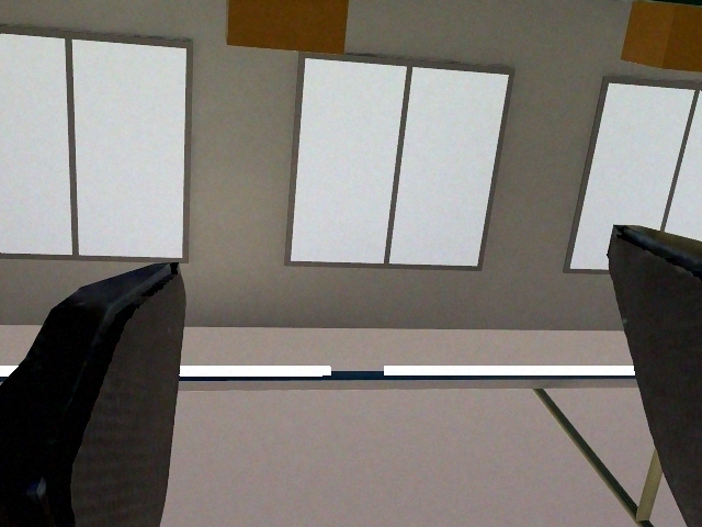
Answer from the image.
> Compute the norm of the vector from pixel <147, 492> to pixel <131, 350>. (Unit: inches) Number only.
0.7
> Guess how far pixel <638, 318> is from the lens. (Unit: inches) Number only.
3.8
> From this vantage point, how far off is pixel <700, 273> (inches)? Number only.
3.2
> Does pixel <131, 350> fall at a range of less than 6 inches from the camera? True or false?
true
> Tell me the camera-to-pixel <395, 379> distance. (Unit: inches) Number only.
79.3
